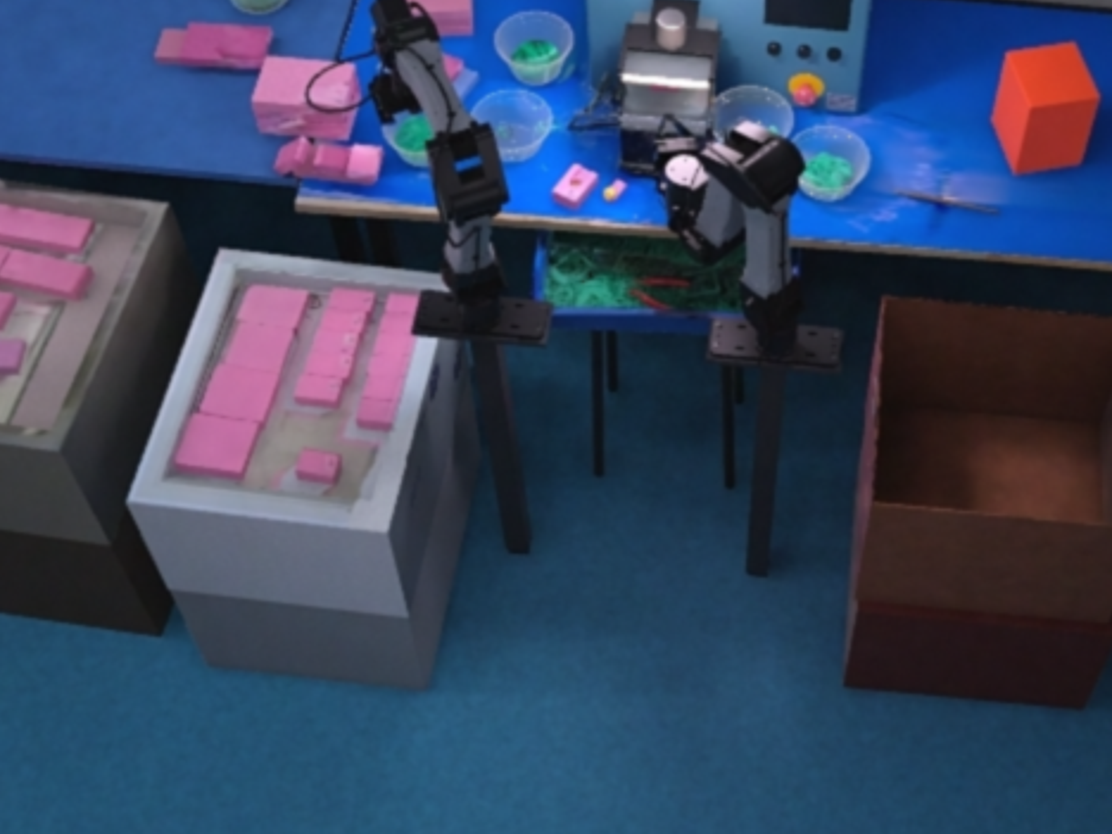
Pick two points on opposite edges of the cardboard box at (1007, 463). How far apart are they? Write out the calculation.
Real size ≈ 51.0 cm
Edges: (994, 612), (1021, 308)
Size in pixels = √((1021 - 994)² + (612 - 308)²) = 305 px
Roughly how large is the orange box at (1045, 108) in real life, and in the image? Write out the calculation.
Real size ≈ 20.8 cm
Edges: (1036, 48), (1055, 168)
Size in pixels = √((1055 - 1036)² + (168 - 48)²) = 121 px
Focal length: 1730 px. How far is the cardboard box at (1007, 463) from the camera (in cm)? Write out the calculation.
Depth = focal length × real size / size in pixels = 1730 × 51.0 / 305 = 289.3 cm
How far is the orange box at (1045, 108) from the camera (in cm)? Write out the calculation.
Depth = focal length × real size / size in pixels = 1730 × 20.8 / 121 = 297.4 cm
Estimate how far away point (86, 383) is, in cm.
272.6
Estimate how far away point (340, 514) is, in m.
2.680
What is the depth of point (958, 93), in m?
3.040
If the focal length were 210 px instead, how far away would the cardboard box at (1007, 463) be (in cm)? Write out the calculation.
Depth = focal length × real size / size in pixels = 210 × 51.0 / 305 = 35.1 cm
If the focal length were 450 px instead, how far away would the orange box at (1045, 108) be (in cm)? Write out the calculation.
Depth = focal length × real size / size in pixels = 450 × 20.8 / 121 = 77.4 cm
